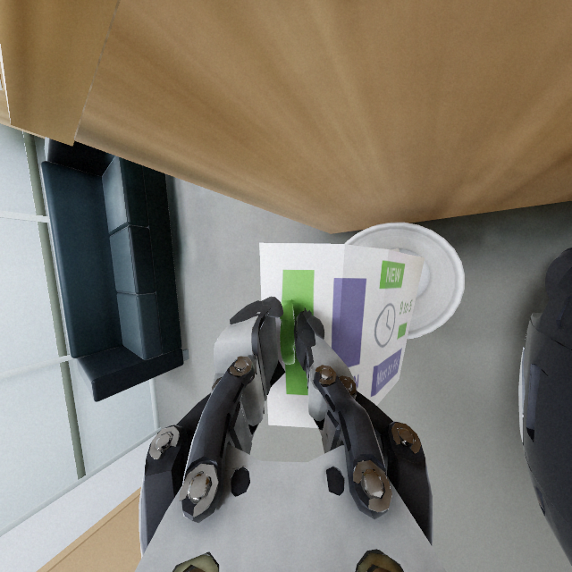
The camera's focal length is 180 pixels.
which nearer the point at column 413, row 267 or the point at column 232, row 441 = point at column 232, row 441
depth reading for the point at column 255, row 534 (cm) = 4
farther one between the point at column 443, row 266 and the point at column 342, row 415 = point at column 443, row 266
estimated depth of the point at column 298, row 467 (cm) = 5
